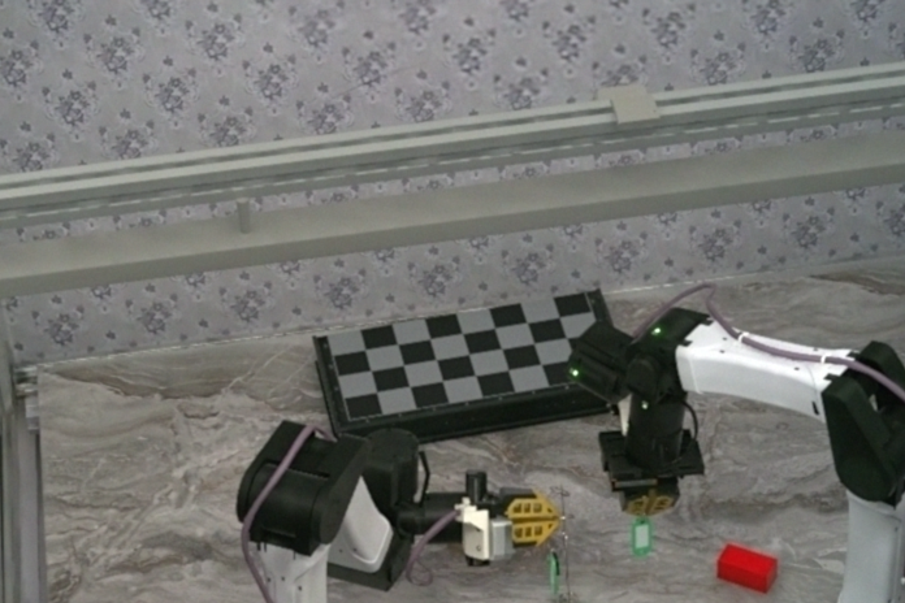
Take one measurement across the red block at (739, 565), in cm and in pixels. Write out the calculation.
Actual size: about 6.8 cm
Endpoints: (718, 558), (776, 578)
Size in pixels = sqrt((776 - 718)^2 + (578 - 558)^2) = 61 px
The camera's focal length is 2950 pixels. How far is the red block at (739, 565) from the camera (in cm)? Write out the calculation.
Distance from the camera = focal length * actual size / size in pixels = 2950 * 6.8 / 61 = 328.9 cm
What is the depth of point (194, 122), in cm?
343.5
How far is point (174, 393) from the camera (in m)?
3.567
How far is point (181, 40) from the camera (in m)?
3.357
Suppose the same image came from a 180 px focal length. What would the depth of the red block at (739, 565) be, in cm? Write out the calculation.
Distance from the camera = focal length * actual size / size in pixels = 180 * 6.8 / 61 = 20.1 cm
